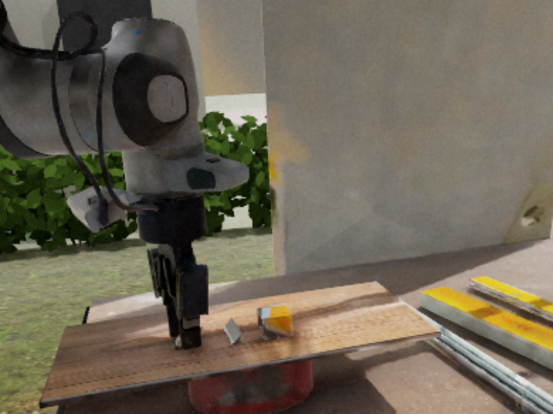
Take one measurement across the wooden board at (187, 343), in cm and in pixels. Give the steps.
Actual size ≈ 42.3 cm
Edge pixels: (51, 368), (405, 304)
Size in the image = √((405 - 51)² + (368 - 304)²) = 360 px
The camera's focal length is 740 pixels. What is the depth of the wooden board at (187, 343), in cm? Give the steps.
Depth = focal length · actual size / size in the image = 740 · 42.3 / 360 = 86.9 cm
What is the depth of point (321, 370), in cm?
98.0
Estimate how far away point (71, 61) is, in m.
0.691
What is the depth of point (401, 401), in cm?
87.5
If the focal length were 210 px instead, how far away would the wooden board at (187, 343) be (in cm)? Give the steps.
Depth = focal length · actual size / size in the image = 210 · 42.3 / 360 = 24.7 cm
